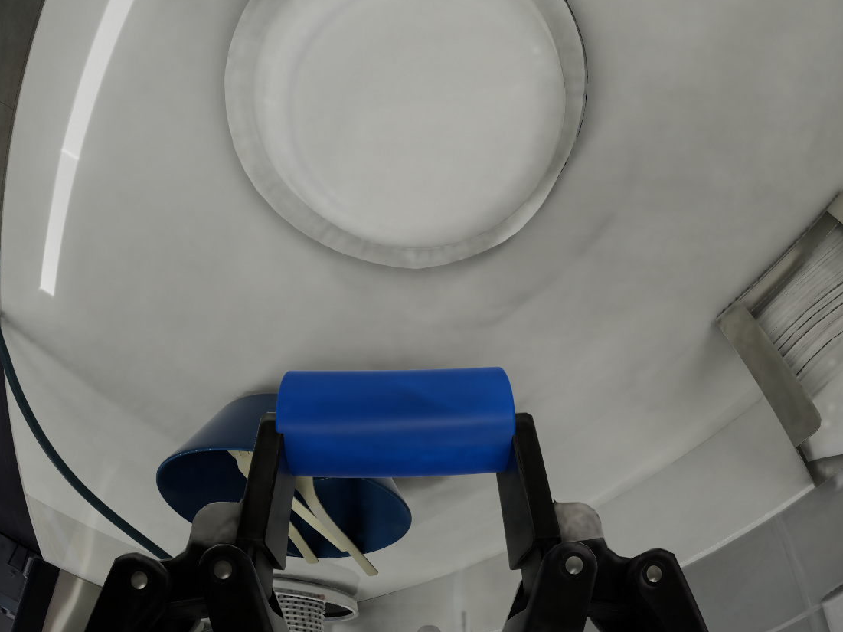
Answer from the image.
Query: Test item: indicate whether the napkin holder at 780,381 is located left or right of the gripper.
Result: right
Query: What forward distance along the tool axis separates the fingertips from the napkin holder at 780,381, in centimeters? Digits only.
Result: 3.8
